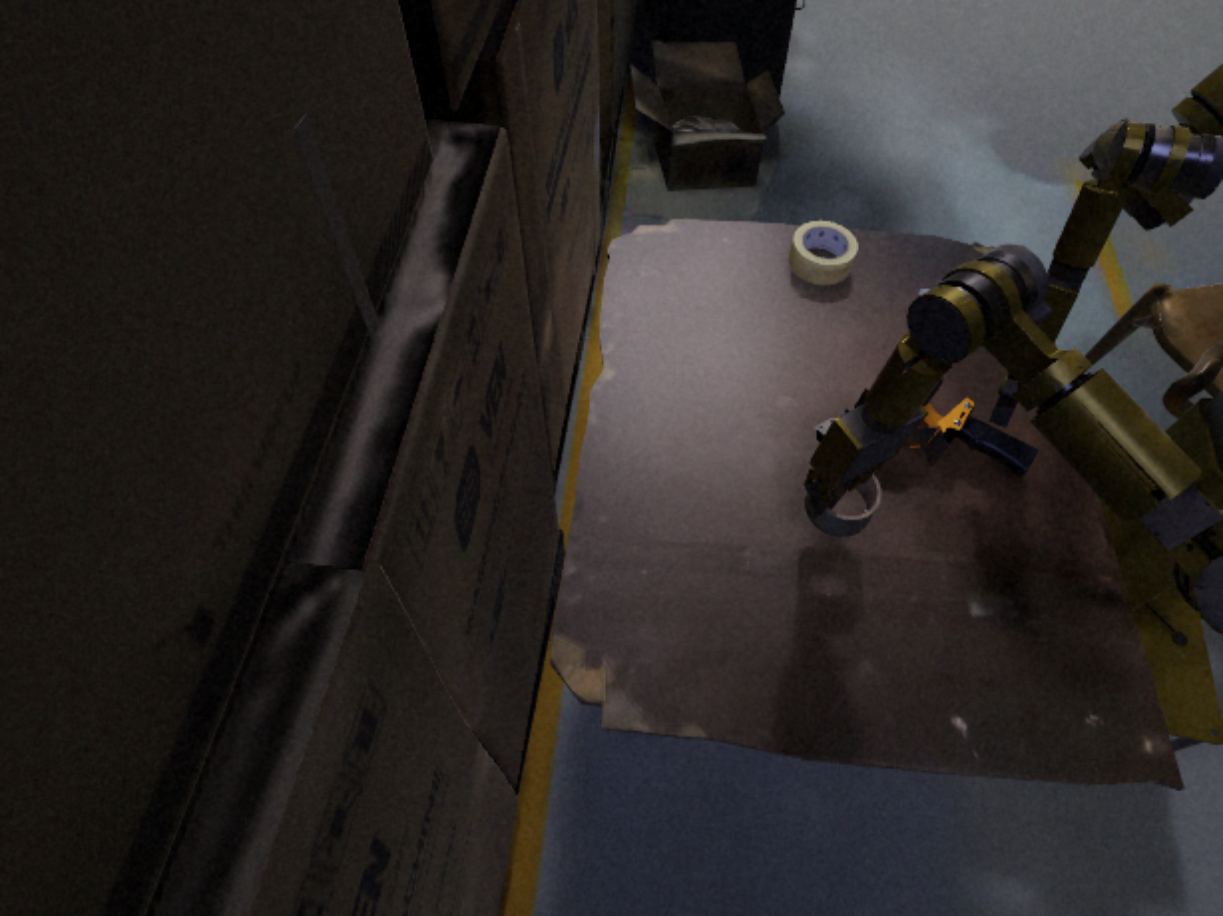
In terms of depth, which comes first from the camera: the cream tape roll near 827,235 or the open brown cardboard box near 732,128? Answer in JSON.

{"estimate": "cream tape roll"}

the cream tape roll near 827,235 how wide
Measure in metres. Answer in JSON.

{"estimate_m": 0.10}

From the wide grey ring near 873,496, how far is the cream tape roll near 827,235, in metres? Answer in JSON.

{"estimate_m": 0.56}

